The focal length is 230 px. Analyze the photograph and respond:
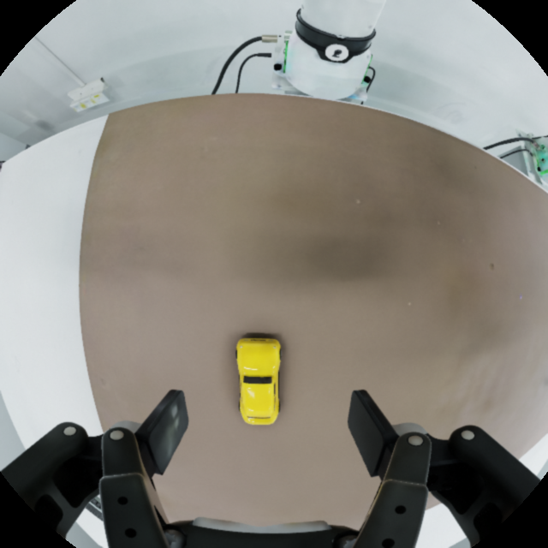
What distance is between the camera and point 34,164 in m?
0.23

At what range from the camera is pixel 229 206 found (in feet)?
0.78

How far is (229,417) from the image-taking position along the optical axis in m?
0.25

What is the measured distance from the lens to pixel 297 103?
0.23m

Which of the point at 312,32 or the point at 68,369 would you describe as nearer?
the point at 312,32

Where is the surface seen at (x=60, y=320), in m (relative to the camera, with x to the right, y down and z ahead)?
(-0.326, 0.071, 0.244)

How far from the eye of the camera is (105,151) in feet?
0.77

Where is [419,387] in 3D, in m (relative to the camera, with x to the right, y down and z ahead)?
(0.198, 0.154, 0.248)

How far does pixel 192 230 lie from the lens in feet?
0.79

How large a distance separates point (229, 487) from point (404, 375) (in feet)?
1.04

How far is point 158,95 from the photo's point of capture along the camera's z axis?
856mm

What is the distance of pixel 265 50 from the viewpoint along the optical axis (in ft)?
2.04

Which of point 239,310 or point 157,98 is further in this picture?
point 157,98

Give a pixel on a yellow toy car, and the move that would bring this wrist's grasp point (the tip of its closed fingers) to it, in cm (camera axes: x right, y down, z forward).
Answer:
(251, 365), offset (-2.0, 2.8, 11.6)

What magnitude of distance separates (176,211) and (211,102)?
0.497 feet

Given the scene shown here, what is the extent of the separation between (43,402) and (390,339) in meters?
0.63

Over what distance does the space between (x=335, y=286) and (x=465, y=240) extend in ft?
0.67
